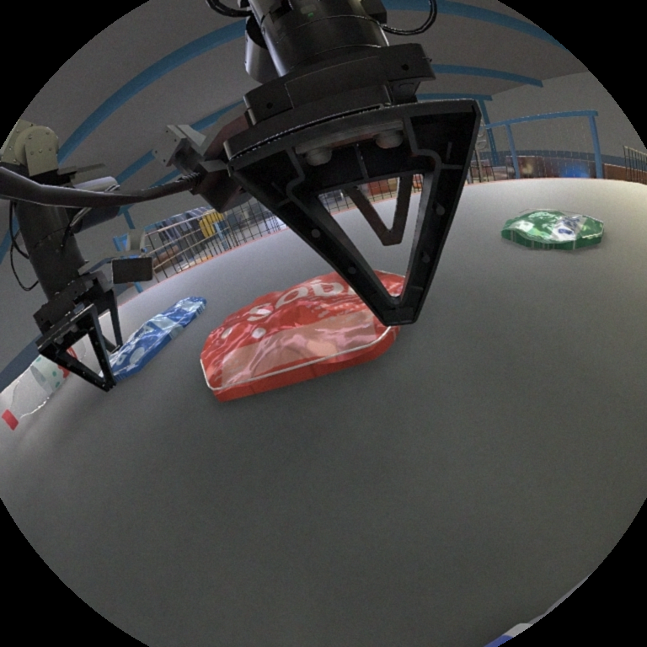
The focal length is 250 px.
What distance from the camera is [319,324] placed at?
132 mm

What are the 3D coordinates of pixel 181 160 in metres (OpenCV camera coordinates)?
(-0.077, -0.089, 0.102)

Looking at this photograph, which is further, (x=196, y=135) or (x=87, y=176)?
(x=87, y=176)

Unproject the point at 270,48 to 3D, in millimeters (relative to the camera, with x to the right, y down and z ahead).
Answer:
(-25, -128, 65)

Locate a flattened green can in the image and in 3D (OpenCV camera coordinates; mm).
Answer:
[534, 227], at (191, -87, 161)

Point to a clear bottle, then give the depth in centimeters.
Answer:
(51,373), 22.9 centimeters

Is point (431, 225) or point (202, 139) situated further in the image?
point (202, 139)

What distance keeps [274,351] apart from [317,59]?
13.4cm

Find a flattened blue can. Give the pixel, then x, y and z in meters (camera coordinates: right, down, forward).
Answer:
(165, 321), at (-0.169, -0.002, 0.235)

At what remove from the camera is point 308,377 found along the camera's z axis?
11.4cm

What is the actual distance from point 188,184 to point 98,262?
0.158m

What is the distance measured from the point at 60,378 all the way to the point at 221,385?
1.343 feet

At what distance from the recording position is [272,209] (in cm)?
6.7

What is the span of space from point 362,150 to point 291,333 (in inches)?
3.59

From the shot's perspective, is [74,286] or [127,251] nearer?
[74,286]

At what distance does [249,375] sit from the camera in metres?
0.118

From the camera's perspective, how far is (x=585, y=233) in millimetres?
127

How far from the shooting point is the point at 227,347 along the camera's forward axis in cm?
14.4

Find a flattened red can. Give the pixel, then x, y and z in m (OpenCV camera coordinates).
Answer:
(286, 333), at (-0.019, 0.005, 0.129)

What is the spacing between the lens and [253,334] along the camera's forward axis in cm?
14.0

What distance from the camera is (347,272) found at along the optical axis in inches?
3.57
